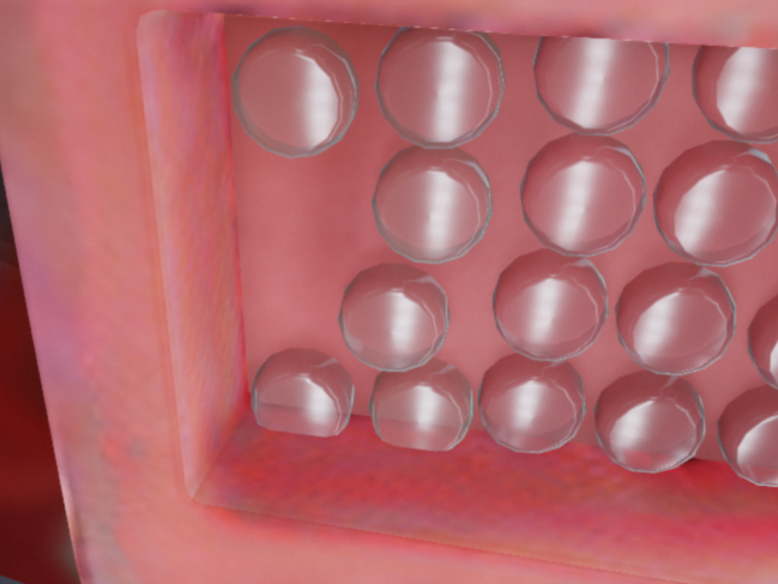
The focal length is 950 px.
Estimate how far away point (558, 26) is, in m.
0.083
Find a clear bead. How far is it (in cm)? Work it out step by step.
Pixel: (384, 336)
Edge pixels: (338, 317), (449, 317)
Apparent span = 449 - 338 = 111 px
Actual span ~ 1.4 cm
Depth = focal length * actual span / apparent span = 950 * 1.4 / 111 = 12.0 cm
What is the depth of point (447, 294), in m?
0.123
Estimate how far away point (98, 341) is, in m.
0.108
